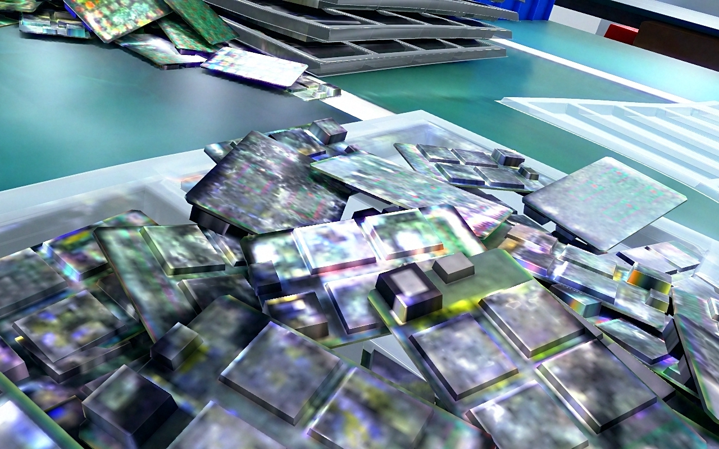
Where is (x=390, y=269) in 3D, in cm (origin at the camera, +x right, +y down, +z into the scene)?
(0.8, 1.2, 15.6)

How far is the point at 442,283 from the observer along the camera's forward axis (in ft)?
0.483

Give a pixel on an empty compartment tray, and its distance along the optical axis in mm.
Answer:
(678, 128), 573 mm

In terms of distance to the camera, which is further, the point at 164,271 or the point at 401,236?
the point at 401,236

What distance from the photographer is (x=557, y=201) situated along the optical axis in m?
0.255

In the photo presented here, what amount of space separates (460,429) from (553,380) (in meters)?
0.027

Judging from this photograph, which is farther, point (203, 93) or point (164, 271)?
point (203, 93)

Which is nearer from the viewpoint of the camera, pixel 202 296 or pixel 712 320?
pixel 202 296

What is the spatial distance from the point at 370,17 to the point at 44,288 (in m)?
0.414

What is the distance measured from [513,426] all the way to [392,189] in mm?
102

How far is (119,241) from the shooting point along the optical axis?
144 mm

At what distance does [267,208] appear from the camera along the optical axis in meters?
0.174

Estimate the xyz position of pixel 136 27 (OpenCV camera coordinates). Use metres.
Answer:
(-0.156, -0.138, 0.418)

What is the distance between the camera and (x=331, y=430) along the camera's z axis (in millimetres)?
106

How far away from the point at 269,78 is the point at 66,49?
131 millimetres

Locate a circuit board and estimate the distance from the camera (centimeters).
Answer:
(618, 198), 26.0 centimeters

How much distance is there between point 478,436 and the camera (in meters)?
0.108

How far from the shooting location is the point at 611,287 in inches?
7.27

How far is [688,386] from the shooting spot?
12.8 cm
